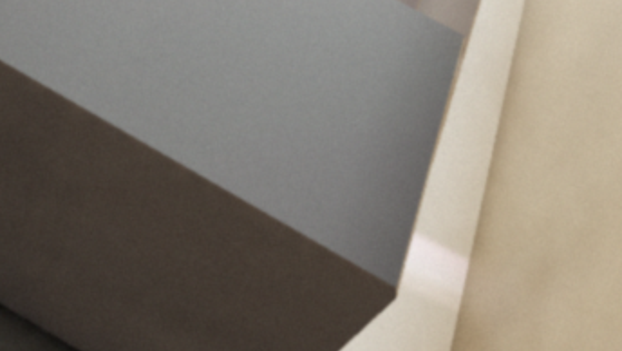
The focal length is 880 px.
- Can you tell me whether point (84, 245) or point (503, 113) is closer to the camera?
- Point (84, 245)
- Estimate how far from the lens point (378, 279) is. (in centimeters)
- 47.3 cm
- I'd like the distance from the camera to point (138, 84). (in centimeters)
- 48.1 cm
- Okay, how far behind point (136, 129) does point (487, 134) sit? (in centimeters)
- 51.6 cm
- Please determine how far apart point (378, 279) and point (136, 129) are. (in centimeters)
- 15.0 cm
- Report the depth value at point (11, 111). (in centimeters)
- 48.2 cm
